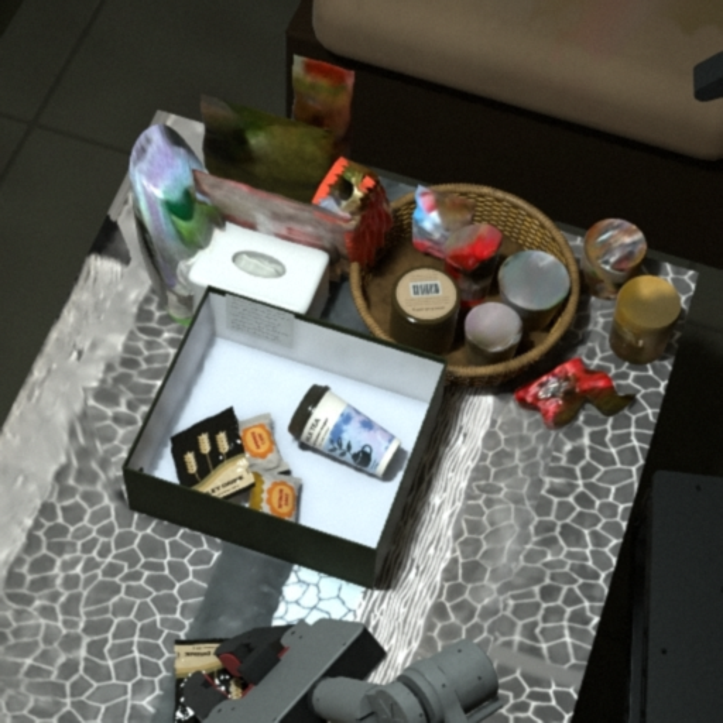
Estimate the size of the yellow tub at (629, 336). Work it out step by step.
Physical size ≈ 12.5 cm
Edge pixels: (626, 361), (659, 278)
Size in pixels = sqrt((659 - 626)^2 + (361 - 278)^2) = 89 px
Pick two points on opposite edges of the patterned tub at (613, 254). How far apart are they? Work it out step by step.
Physical size ≈ 11.2 cm
Edge pixels: (604, 299), (620, 220)
Size in pixels = sqrt((620 - 604)^2 + (299 - 220)^2) = 81 px
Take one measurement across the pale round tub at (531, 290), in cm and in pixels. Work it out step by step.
Physical size ≈ 9.9 cm
Edge pixels: (511, 255), (554, 313)
Size in pixels = sqrt((554 - 511)^2 + (313 - 255)^2) = 72 px
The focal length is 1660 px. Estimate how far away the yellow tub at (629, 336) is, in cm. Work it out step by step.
Distance from the camera = focal length * physical size / size in pixels = 1660 * 12.5 / 89 = 233.1 cm
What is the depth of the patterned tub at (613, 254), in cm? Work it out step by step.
Distance from the camera = focal length * physical size / size in pixels = 1660 * 11.2 / 81 = 229.5 cm
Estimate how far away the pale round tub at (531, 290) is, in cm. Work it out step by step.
Distance from the camera = focal length * physical size / size in pixels = 1660 * 9.9 / 72 = 228.2 cm
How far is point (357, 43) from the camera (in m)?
2.65
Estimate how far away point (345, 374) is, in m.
2.25
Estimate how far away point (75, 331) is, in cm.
228.5
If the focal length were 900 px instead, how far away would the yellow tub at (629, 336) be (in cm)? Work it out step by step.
Distance from the camera = focal length * physical size / size in pixels = 900 * 12.5 / 89 = 126.4 cm
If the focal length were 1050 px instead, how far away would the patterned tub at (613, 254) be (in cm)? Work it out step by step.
Distance from the camera = focal length * physical size / size in pixels = 1050 * 11.2 / 81 = 145.2 cm
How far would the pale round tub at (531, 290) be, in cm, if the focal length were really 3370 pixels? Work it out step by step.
Distance from the camera = focal length * physical size / size in pixels = 3370 * 9.9 / 72 = 463.4 cm
